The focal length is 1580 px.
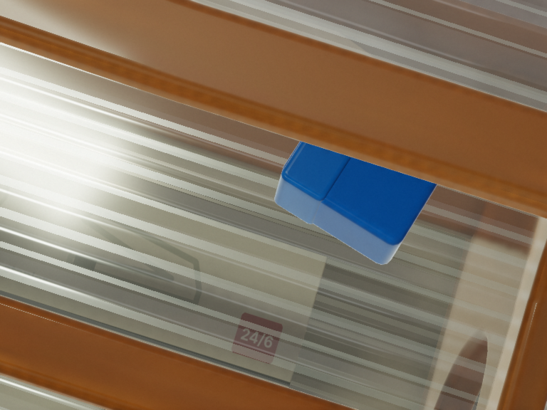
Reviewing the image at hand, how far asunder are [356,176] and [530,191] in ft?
0.40

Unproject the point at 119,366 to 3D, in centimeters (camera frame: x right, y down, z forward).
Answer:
(-4.2, 4.4, 42.6)

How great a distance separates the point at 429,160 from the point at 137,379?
0.15 meters

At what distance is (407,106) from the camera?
1.017 ft

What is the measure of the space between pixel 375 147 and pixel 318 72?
0.02 meters

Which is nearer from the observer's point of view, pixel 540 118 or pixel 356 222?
pixel 540 118

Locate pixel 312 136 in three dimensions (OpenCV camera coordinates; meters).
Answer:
(0.008, -0.013, 0.309)

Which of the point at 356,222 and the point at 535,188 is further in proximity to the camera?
the point at 356,222

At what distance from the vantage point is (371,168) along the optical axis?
42.7cm

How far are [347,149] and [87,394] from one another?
145 millimetres

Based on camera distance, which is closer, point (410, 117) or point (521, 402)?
point (410, 117)

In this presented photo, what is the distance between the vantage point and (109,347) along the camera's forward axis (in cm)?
42.8

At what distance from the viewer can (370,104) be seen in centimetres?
30.9

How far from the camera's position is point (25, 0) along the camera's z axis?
1.016 ft

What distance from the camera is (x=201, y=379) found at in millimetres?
427

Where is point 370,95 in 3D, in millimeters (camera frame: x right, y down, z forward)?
(19, -22, 310)

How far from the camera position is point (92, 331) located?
42.9 cm

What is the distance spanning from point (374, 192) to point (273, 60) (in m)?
0.12

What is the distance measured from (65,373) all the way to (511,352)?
0.12 m

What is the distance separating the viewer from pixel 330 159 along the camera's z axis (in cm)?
42.6

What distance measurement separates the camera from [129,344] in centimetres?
42.9
